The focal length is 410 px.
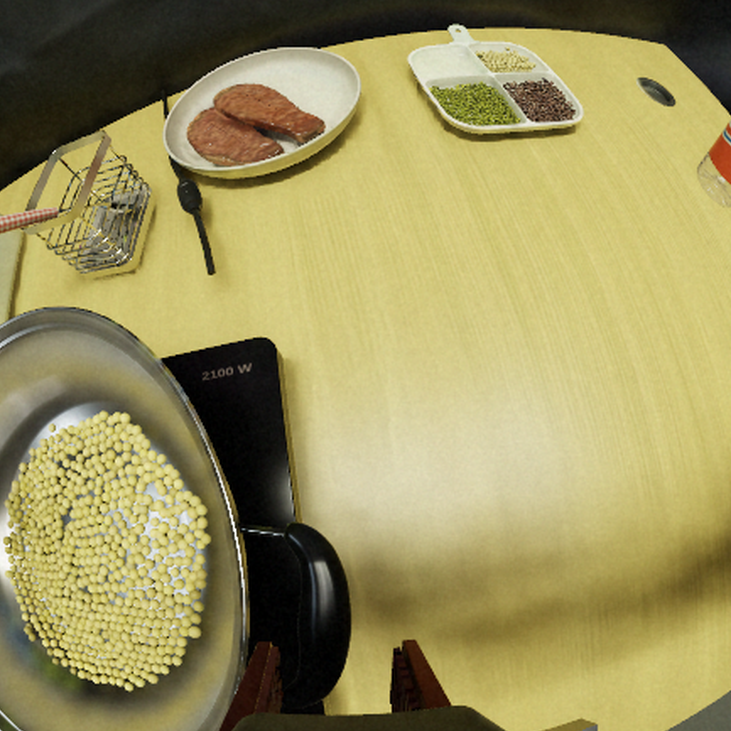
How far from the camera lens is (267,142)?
13.54 inches

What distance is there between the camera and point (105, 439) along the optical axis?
23.1cm

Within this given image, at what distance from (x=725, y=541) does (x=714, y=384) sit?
0.428ft

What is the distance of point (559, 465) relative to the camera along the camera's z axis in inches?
10.24

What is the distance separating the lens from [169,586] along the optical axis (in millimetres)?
199

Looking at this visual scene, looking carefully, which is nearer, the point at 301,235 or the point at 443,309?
the point at 443,309

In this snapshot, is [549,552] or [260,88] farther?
[260,88]

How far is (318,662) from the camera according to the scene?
4.85 inches

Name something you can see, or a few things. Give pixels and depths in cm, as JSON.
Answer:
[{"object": "silver wire basket", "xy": [147, 201], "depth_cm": 33.8}, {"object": "clear water bottle", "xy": [723, 169], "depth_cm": 27.5}, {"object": "black power cord", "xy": [191, 189], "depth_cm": 31.0}]

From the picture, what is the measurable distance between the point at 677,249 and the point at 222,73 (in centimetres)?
51.9

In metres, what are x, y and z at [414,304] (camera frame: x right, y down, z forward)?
(0.036, -0.045, 0.302)

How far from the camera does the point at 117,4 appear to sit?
261 mm

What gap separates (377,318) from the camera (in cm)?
30.1

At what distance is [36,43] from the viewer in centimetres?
24.9

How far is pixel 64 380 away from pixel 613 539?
0.400m

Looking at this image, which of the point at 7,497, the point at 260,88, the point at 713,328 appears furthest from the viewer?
the point at 260,88

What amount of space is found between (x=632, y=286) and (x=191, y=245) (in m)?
0.384

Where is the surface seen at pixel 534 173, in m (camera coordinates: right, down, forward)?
(0.158, -0.177, 0.332)
